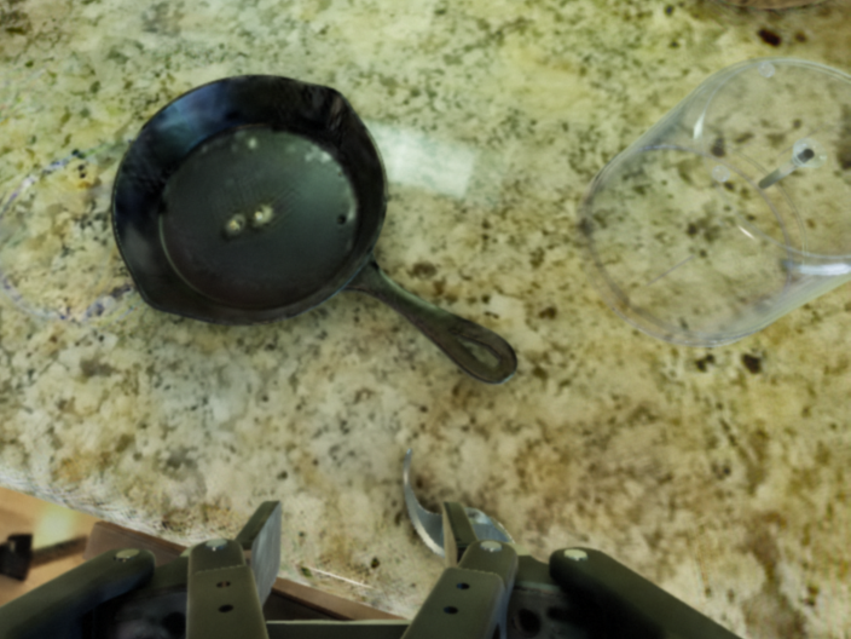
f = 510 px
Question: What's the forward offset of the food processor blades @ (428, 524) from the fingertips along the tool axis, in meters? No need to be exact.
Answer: 0.10 m

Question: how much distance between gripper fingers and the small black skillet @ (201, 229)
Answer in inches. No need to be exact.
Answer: 9 in

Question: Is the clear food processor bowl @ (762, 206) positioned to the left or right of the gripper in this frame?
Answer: Right

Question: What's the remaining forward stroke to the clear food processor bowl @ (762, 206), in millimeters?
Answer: 39 mm

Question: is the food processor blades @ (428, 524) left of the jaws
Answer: No

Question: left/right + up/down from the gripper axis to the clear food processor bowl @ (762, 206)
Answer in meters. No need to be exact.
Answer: Right by 0.17 m and up by 0.12 m

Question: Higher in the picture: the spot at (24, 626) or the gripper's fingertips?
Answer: The gripper's fingertips

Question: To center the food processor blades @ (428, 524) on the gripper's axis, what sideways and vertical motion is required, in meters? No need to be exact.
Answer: Right by 0.03 m and down by 0.03 m

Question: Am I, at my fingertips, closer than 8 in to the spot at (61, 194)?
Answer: No

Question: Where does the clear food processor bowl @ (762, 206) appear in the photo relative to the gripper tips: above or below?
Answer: Above

